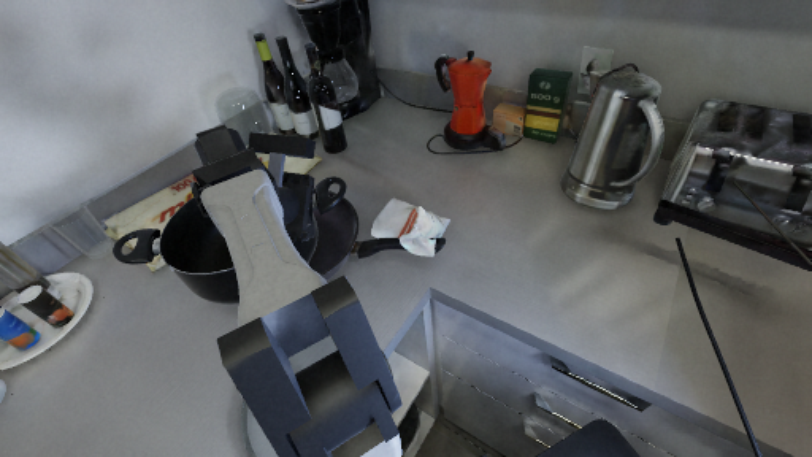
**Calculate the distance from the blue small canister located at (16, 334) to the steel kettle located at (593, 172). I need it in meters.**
1.191 meters

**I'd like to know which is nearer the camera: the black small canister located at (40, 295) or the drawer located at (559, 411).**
the black small canister

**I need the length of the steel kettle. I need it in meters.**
0.289 meters

